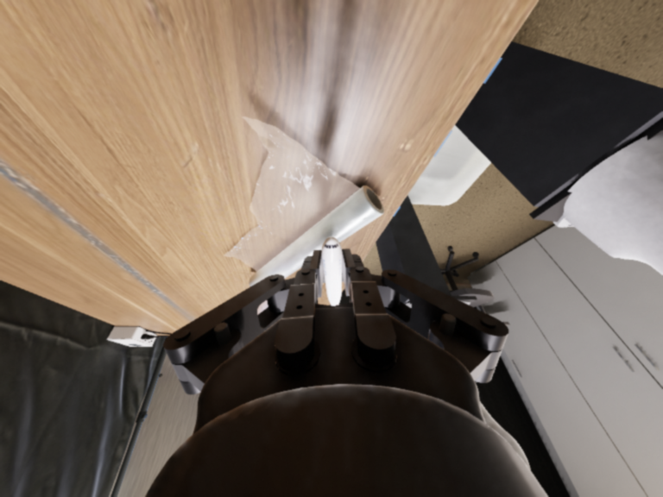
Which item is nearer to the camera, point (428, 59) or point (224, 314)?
point (224, 314)

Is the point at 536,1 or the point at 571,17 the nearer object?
the point at 536,1

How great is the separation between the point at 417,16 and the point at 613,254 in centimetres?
37.2

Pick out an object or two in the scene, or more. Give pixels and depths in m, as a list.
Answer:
- clear plastic wrap (301, 195): 0.259 m
- white box (128, 339): 0.664 m

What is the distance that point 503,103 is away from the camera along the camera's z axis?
1.141ft

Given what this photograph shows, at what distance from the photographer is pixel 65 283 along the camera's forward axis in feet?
1.380

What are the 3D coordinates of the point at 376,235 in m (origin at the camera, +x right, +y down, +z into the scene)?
(0.080, -0.022, 0.341)

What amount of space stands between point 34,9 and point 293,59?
168mm

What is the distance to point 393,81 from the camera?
16.7 cm

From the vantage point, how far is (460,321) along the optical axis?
0.249 feet

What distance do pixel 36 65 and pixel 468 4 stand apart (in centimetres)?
32.5

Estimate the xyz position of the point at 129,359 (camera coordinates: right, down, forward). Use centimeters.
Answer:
(-79.7, 43.7, 75.7)

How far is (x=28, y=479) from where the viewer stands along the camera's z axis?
45.7 cm

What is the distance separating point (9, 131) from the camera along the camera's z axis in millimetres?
183

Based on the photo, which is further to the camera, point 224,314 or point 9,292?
point 9,292

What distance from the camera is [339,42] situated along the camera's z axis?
0.481 feet

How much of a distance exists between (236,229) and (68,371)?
0.729 metres

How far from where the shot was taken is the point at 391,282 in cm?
10.5
